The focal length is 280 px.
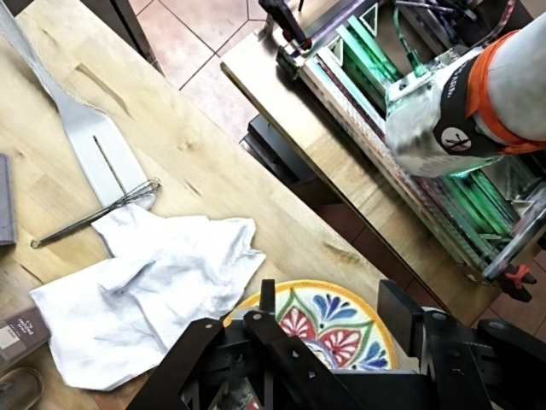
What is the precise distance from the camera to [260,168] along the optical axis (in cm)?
39.2

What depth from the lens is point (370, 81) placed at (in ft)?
1.46

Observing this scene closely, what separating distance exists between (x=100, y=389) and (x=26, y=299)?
0.14m

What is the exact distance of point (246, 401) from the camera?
368 mm

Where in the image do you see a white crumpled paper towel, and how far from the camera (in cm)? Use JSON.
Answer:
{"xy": [194, 278], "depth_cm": 35.7}

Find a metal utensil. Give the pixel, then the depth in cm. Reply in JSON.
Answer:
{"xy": [89, 219], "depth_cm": 34.9}

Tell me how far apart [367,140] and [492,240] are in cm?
27.5

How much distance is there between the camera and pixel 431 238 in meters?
0.49

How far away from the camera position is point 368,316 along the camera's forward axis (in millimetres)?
386

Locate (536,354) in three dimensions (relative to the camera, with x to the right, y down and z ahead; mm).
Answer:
(86, 49, 92)

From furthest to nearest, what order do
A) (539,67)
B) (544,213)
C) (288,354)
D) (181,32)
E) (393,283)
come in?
(181,32) > (544,213) > (539,67) > (393,283) > (288,354)

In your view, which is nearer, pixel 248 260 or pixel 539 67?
pixel 539 67

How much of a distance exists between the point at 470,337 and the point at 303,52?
425 millimetres

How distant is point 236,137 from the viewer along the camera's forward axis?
4.318 ft

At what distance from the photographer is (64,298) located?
338 mm

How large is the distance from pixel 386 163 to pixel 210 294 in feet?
1.05

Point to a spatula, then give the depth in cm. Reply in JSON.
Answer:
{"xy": [129, 174], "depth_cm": 36.4}

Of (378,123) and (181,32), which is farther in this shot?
(181,32)

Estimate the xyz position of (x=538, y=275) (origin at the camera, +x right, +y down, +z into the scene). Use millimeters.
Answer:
(1429, 379, 1511)

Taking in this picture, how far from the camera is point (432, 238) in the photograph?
49.2cm
